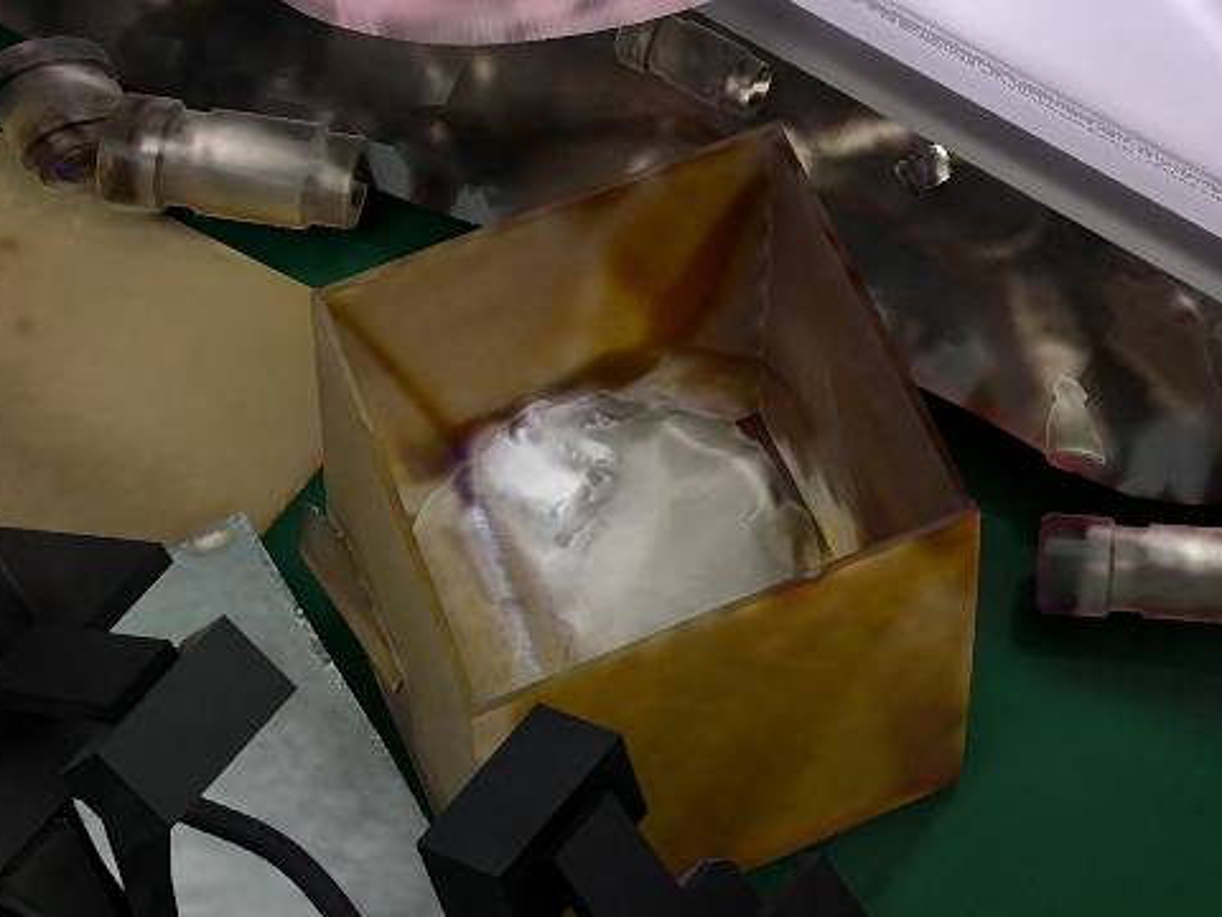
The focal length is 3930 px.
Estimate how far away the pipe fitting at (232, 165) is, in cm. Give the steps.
True size: about 3.5 cm
Edges: (225, 218), (240, 112)
Size in the image = sqrt((240 - 225)^2 + (218 - 112)^2) = 107 px
Distance from the camera = focal length * true size / size in the image = 3930 * 3.5 / 107 = 128.6 cm
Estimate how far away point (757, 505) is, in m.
1.117
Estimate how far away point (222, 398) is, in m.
1.233
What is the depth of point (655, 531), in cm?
112.9
